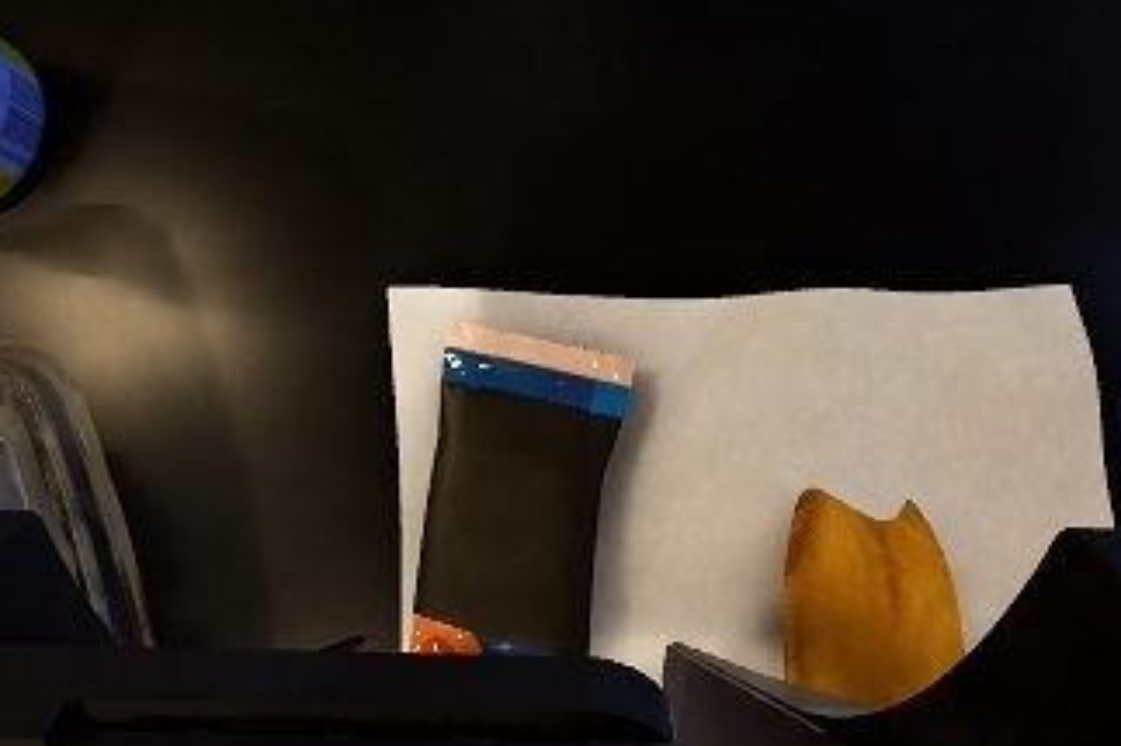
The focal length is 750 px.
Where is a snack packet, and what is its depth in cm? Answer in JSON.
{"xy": [522, 581], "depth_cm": 17.0}
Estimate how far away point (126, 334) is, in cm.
20.7
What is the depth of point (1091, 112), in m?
0.195
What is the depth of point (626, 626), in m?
0.180
